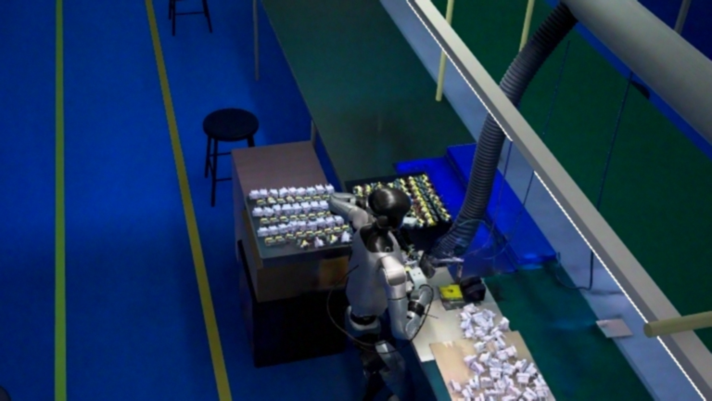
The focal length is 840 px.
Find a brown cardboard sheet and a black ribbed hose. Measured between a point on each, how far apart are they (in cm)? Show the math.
Brown cardboard sheet: pixel (451, 352), depth ≈ 290.1 cm
Black ribbed hose: pixel (518, 69), depth ≈ 267.5 cm
Offset in the image plane ≈ 96.2 cm
Depth offset = 290.1 - 267.5 = 22.6 cm
Distance = sqrt(offset in the image plane^2 + depth offset^2) = sqrt(96.2^2 + 22.6^2) = 98.8 cm
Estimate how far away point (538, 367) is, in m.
2.872
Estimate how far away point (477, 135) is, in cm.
400.5
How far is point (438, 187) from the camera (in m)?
3.662
